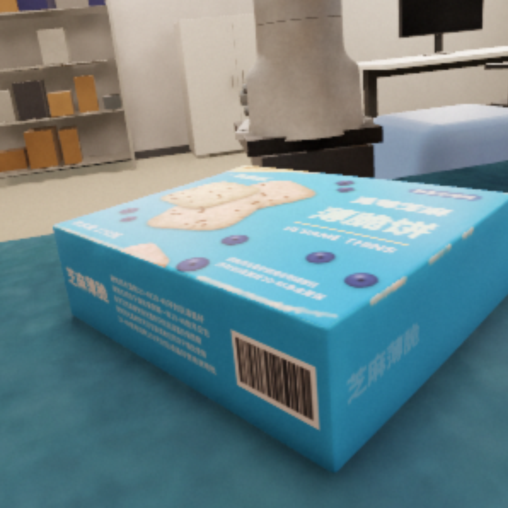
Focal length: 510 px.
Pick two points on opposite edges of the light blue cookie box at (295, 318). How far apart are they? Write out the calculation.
True span ≈ 17.7 cm
Edges: (68, 295), (467, 337)
Span in pixels = √((467 − 68)² + (337 − 295)²) = 401 px
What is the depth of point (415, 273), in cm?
16.2
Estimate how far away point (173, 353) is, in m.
0.196
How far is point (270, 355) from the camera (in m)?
0.154
